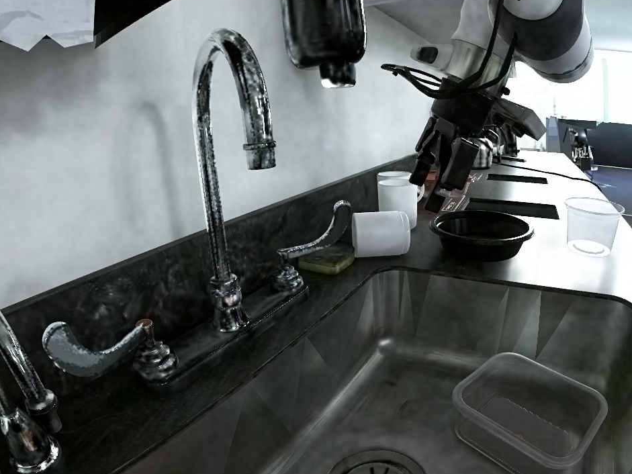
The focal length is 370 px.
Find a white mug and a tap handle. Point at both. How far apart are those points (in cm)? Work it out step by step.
White mug: at (379, 240), depth ≈ 53.8 cm
Tap handle: at (69, 352), depth ≈ 21.8 cm
Offset in the image plane ≈ 30.5 cm
Depth offset = 53.8 − 21.8 = 32.0 cm
Total distance = √(offset in the image plane² + depth offset²) = √(30.5² + 32.0²) = 44.2 cm
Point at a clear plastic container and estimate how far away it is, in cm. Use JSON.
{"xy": [516, 429], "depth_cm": 34.0}
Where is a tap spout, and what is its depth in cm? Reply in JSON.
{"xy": [205, 64], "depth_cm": 28.1}
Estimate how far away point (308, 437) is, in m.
0.396
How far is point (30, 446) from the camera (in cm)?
19.5
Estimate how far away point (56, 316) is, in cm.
28.7
